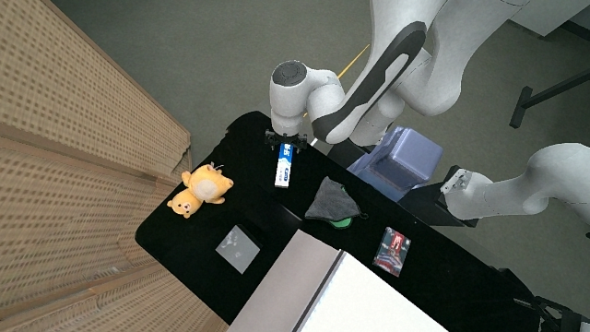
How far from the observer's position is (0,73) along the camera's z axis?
0.466m

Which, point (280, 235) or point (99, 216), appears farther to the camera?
point (99, 216)

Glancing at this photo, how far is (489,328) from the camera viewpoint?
2.085 ft

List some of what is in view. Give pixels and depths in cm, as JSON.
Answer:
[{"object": "gray towel", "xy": [336, 196], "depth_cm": 71.0}, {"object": "gray box", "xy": [232, 247], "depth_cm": 57.6}, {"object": "yellow plush toy", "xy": [211, 183], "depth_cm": 62.0}]

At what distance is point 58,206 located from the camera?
1.968 feet

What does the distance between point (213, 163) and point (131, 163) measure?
0.447 metres

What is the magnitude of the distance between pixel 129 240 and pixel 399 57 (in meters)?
1.325

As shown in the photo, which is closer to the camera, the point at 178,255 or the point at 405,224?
the point at 178,255

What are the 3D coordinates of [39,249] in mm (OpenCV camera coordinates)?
(-825, 269, 572)

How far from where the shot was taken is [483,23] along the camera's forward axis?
1.077 ft

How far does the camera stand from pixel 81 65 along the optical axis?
692 millimetres

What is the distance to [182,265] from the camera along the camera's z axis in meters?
0.630

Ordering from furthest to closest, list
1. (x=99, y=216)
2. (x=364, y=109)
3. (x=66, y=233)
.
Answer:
(x=99, y=216) > (x=66, y=233) > (x=364, y=109)

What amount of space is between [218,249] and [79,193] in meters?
0.578

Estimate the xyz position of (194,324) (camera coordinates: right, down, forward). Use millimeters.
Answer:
(-508, 803, 902)

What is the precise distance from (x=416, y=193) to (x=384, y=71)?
34.84 inches

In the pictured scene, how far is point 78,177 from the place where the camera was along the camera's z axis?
64.5cm

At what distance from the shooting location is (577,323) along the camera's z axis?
350 millimetres
